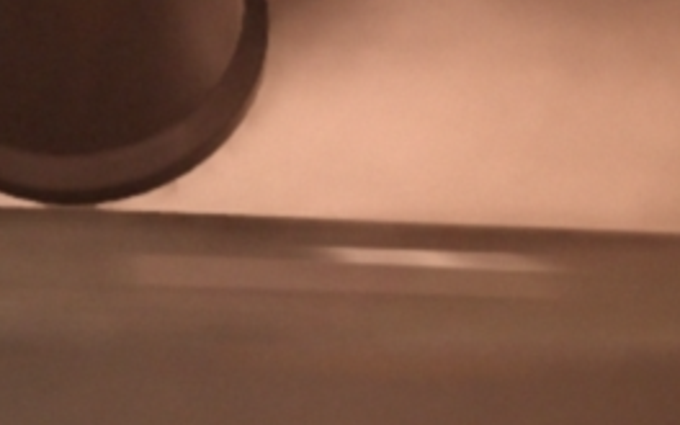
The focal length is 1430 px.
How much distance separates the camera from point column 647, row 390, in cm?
Approx. 13.3 centimetres
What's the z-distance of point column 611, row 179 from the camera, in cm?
Approx. 13.9 centimetres
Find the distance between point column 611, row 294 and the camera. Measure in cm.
Approx. 12.7 centimetres
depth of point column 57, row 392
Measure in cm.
Approx. 13.7 centimetres
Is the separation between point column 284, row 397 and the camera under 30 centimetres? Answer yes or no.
Yes
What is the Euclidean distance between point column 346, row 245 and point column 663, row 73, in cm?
Approx. 4.0 centimetres
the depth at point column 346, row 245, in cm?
Approx. 12.9 centimetres
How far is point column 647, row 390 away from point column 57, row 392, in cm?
Approx. 5.6 centimetres
